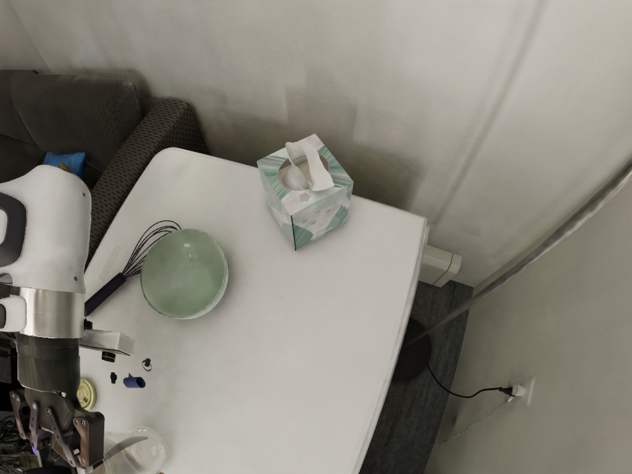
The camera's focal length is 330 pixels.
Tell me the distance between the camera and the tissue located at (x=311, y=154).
43.6 cm.

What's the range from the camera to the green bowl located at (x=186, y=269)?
55.4 cm.

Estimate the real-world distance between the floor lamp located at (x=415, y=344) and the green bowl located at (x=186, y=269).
89.3 cm.

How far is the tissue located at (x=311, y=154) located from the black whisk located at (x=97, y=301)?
46.6 cm.

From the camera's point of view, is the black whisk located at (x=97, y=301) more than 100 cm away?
No.

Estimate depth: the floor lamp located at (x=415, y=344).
112.5 cm.

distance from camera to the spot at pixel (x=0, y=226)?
20.7 cm.

